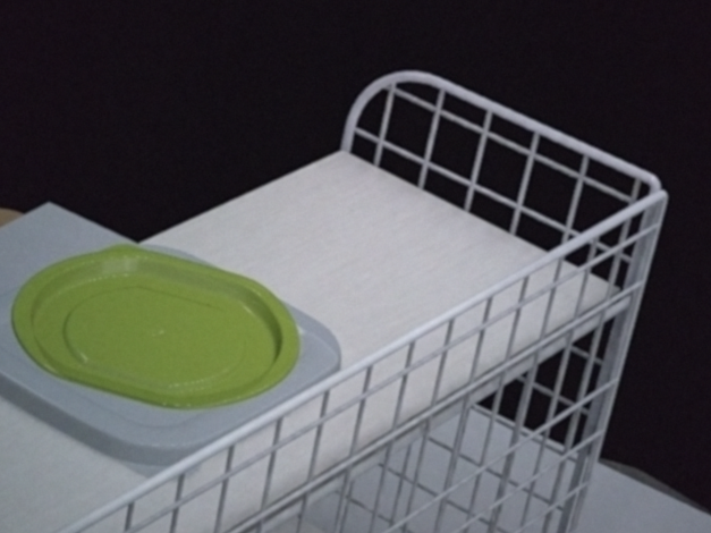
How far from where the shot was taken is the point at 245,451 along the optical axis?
87.7 cm

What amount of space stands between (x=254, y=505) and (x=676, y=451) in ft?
4.153

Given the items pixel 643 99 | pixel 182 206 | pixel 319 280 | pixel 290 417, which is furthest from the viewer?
pixel 182 206

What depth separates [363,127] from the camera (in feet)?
6.984

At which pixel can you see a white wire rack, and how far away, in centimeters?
[467,295], 100.4 centimeters

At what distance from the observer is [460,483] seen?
95.6 centimetres

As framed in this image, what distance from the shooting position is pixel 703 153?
1.959 meters

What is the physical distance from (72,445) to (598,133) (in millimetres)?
1189

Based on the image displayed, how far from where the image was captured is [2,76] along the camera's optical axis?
2.333 meters

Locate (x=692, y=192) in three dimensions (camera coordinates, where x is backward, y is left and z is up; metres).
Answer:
(-1.977, -0.265, 0.058)

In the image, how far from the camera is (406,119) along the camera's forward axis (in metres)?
2.091

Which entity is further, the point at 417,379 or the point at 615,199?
the point at 615,199

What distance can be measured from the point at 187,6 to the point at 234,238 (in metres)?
1.215

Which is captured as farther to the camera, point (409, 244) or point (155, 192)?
point (155, 192)

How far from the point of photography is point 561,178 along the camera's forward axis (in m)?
2.045

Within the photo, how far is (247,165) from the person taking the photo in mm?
2199

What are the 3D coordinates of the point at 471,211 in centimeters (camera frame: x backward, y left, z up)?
(-211.5, -9.7, 4.6)

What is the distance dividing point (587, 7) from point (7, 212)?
2.200 feet
